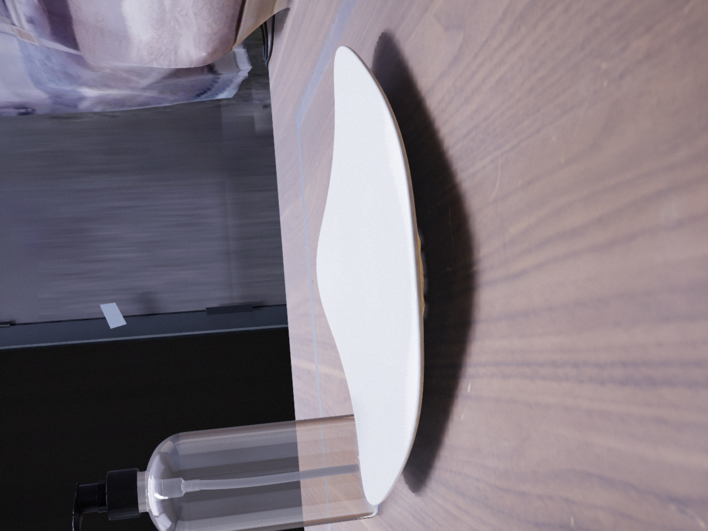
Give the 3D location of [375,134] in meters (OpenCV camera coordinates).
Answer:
(0.011, -0.070, 0.427)

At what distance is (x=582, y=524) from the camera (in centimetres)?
24.3

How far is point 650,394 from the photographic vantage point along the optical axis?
7.94 inches

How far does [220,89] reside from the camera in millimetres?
1207

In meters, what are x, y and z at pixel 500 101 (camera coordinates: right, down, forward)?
(0.052, -0.059, 0.283)

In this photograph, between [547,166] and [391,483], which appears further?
[391,483]

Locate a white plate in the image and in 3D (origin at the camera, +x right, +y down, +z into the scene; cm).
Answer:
(373,345), at (1.2, 4.9, 48.6)

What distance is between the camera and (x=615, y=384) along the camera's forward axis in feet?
0.716

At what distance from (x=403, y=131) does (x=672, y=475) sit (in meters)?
0.253

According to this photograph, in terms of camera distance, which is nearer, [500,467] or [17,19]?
[500,467]

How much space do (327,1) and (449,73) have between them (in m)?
0.288

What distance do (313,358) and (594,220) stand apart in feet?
1.919

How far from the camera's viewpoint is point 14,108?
3.882ft

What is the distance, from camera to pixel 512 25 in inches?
10.60

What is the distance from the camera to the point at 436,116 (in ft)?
1.168

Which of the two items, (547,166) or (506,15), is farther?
(506,15)

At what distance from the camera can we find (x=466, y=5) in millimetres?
310

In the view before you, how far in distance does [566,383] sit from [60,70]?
87.1 cm
